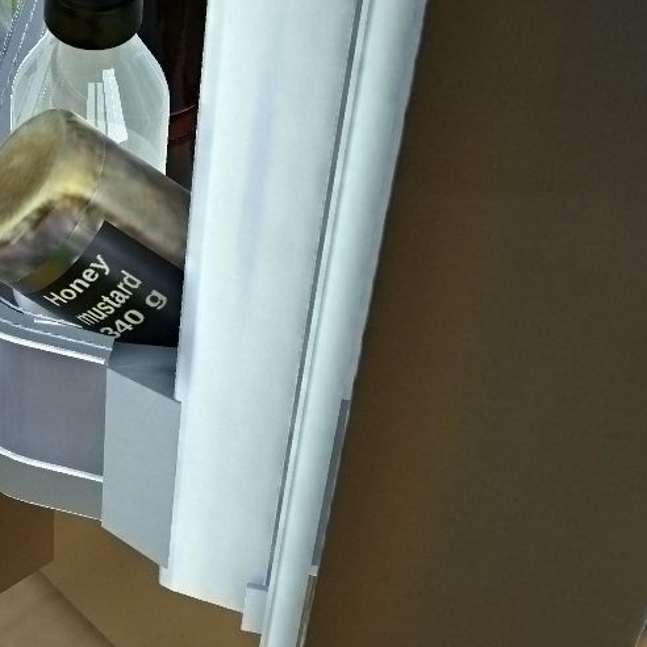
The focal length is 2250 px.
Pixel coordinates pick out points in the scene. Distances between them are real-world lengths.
The Euclidean distance from the spot at pixel (296, 57) to the spot at pixel (506, 255) measures 0.07 metres.
The spot at pixel (216, 329) has a depth from the camera of 0.66 metres.
The estimated depth of the spot at pixel (579, 360) from the camera is 0.57 metres.
Of the spot at pixel (296, 57) and the spot at pixel (474, 3), nearest the camera position is the spot at pixel (474, 3).
A straight line from the spot at pixel (261, 556) to the spot at pixel (216, 329) would be 0.12 metres long.
When the spot at pixel (509, 314) and the spot at pixel (261, 556) are compared by camera distance, the farther is the spot at pixel (261, 556).
Along the camera's viewing axis, the spot at pixel (506, 255) is 0.54 metres out.
